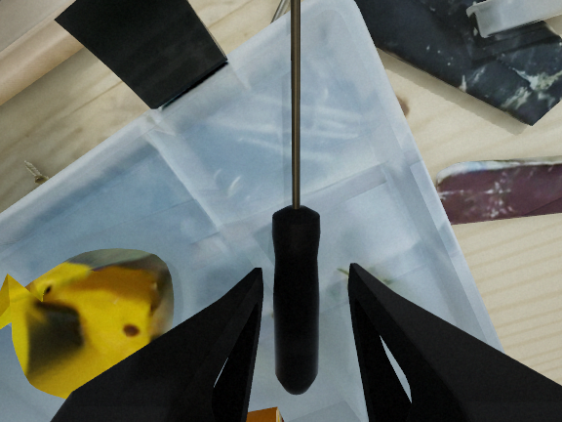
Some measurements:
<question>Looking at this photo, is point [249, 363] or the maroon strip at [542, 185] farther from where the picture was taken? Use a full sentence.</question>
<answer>Of point [249, 363] and the maroon strip at [542, 185], the more remote from the camera is the maroon strip at [542, 185].</answer>
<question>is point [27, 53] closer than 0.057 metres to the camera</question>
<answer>No</answer>
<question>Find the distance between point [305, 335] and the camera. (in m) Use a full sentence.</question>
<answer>Seen from the camera, point [305, 335] lies at a depth of 0.111 metres.</answer>
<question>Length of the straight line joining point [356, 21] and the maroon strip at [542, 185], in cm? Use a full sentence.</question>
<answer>The real-world distance between point [356, 21] and the maroon strip at [542, 185] is approximately 13.8 centimetres.</answer>
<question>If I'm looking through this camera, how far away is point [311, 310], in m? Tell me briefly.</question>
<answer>In camera coordinates, point [311, 310] has a depth of 0.109 metres.</answer>
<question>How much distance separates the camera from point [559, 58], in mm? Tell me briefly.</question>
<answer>The camera sees point [559, 58] at a depth of 114 millimetres.</answer>
